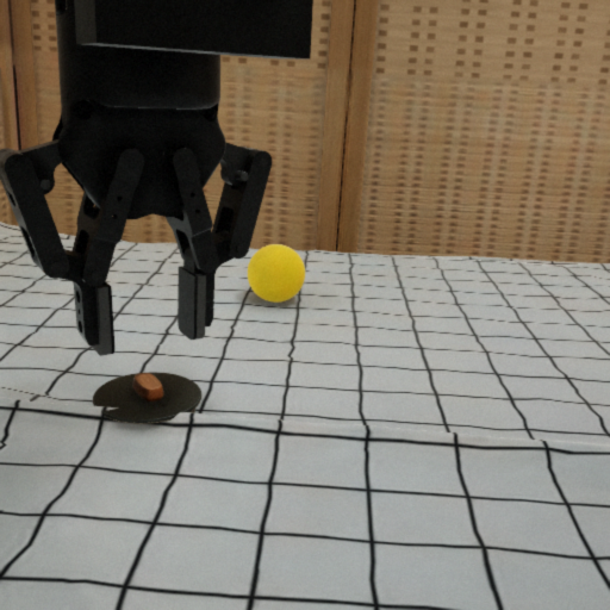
### Please determine whether the point at <497, 402> is closer to the camera than the yellow ball at <273, 271>.
Yes

### How much farther off is the point at <154, 344> than the point at <88, 297>? Answer in centimeters.
14.8

### Estimate the true distance between the point at <88, 297> and the yellow ball at <273, 271>. Answer in centimeters.
24.5

### If I drew a straight line from the point at <10, 428> to the point at <375, 285>, how long would it be? Answer in centimeters.
37.7

### Along the viewing direction, how far away is the point at <10, 428>? Answer in centimeters.
35.9

### Seen from the camera, which is farther off, the point at <375, 285> or the point at <163, 6>?
point at <375, 285>

